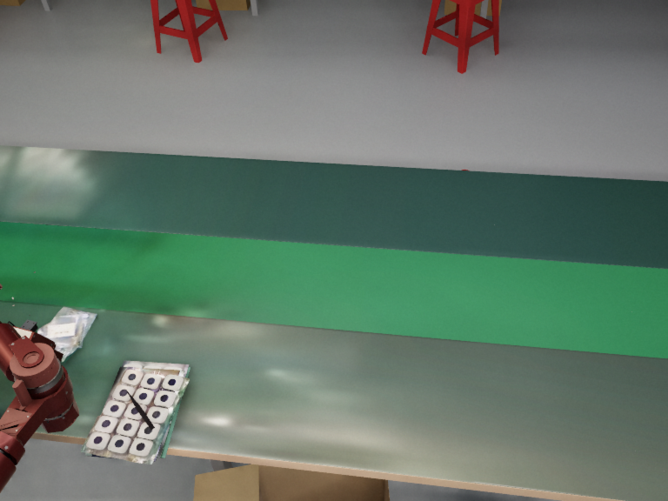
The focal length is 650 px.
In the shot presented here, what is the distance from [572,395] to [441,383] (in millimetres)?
290

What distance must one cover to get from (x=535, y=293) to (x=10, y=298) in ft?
4.521

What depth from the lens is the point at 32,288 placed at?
1.746 metres

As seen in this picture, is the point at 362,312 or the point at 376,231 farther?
the point at 376,231

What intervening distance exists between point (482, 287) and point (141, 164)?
1150 millimetres

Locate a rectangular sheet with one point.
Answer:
(123, 440)

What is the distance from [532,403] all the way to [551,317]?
0.257 meters

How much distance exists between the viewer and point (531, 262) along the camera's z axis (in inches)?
67.80

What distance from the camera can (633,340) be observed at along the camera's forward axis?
60.51 inches

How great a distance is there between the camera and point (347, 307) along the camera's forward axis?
5.406ft

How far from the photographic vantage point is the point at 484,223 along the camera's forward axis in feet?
5.997

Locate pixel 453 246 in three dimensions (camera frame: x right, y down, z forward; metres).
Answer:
(0.328, -0.011, 1.771)

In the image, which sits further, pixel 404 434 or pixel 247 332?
pixel 247 332

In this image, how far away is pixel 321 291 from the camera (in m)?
1.688

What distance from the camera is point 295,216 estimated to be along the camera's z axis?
6.187 ft

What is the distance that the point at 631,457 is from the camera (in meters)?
1.338

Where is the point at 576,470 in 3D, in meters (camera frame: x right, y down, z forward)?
(0.496, 0.451, 1.323)

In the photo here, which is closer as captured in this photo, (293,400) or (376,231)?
(293,400)
